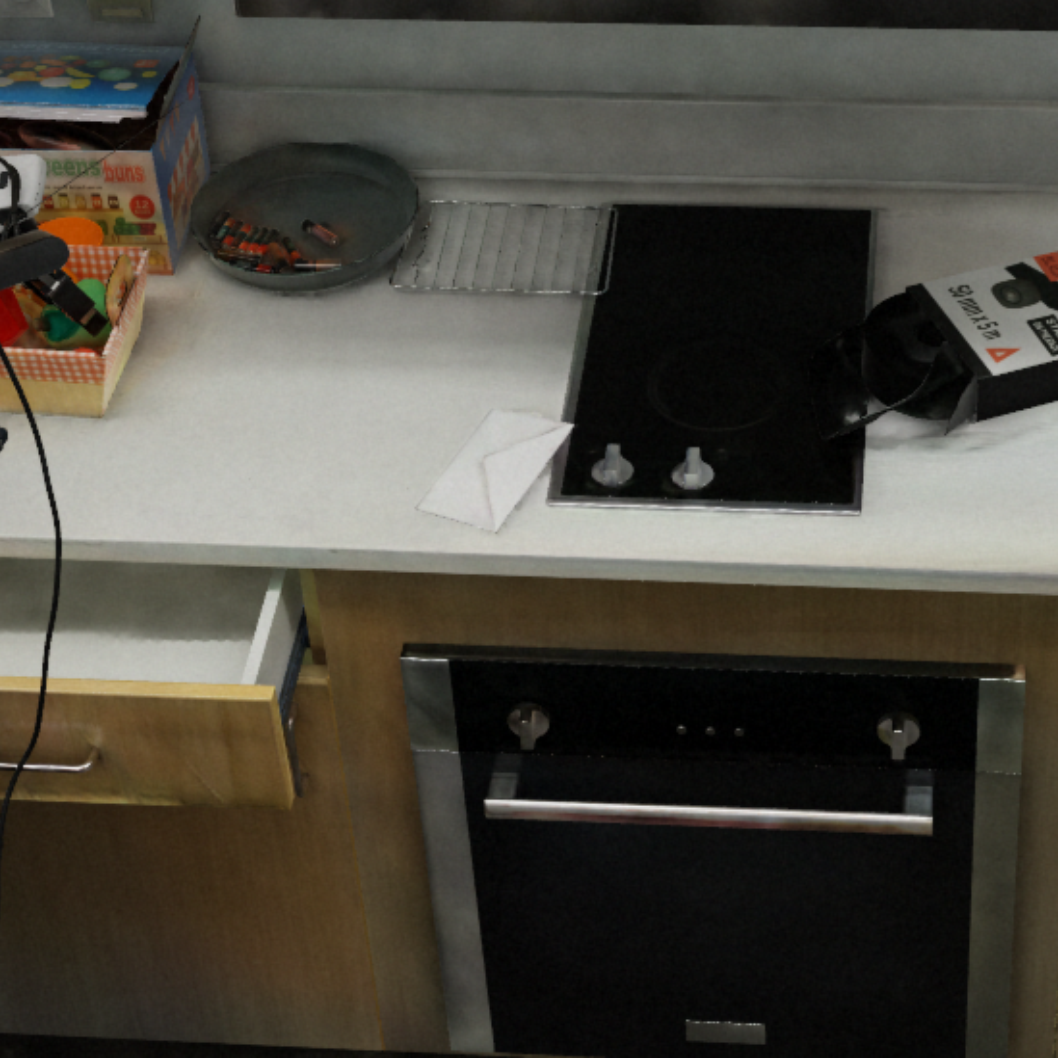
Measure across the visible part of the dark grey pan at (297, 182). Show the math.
Actual size ≈ 23.9 cm
Edges: (189, 217), (413, 217)
Size in pixels = 413 − 189 = 224 px
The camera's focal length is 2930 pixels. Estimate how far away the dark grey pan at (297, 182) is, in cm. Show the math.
Depth = focal length × actual size / size in pixels = 2930 × 23.9 / 224 = 312.6 cm
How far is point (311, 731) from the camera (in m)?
2.943
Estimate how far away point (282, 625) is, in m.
2.823
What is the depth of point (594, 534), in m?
2.764
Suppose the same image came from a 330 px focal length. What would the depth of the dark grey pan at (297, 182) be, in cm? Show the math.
Depth = focal length × actual size / size in pixels = 330 × 23.9 / 224 = 35.2 cm
